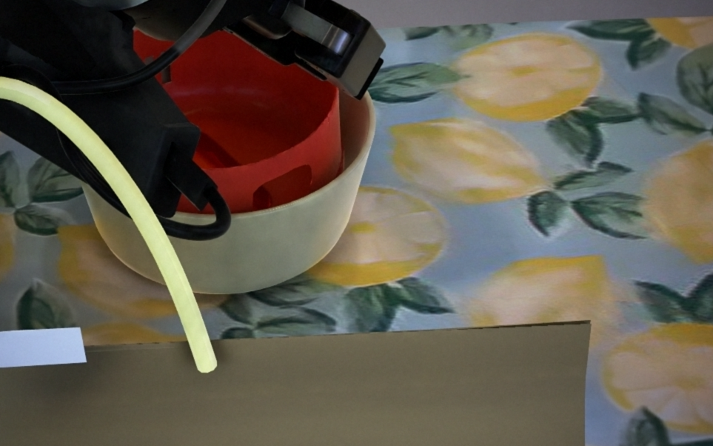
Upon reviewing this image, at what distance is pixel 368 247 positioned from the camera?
4.565 ft

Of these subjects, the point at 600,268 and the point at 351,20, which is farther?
the point at 600,268

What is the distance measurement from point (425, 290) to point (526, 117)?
14.4 centimetres

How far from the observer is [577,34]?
60.04 inches

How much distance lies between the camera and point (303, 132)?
140.0 cm

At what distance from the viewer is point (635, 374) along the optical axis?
1.322 meters

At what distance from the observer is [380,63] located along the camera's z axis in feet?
4.198

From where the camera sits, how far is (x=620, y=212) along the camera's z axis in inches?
55.52

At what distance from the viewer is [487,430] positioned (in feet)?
2.667

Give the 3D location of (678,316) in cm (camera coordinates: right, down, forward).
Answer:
(15.1, 4.4, 135.2)

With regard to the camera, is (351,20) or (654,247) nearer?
(351,20)

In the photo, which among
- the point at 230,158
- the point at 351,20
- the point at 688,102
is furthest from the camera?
the point at 688,102

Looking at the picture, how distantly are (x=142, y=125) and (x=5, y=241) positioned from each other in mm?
310

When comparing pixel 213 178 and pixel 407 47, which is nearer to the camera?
pixel 213 178

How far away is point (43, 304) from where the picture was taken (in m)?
1.359

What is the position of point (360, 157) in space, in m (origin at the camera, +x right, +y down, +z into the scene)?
(0.002, -0.030, 1.340)

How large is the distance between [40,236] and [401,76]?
218 millimetres

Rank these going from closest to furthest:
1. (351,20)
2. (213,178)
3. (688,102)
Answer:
(351,20) → (213,178) → (688,102)

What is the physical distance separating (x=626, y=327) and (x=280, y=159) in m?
0.182

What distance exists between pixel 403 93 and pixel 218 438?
69.1 centimetres

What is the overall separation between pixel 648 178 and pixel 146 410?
66.5 cm

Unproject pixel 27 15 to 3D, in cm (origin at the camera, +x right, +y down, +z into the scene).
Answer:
(-13.0, -8.2, 114.0)

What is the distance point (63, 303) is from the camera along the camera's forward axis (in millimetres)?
1359
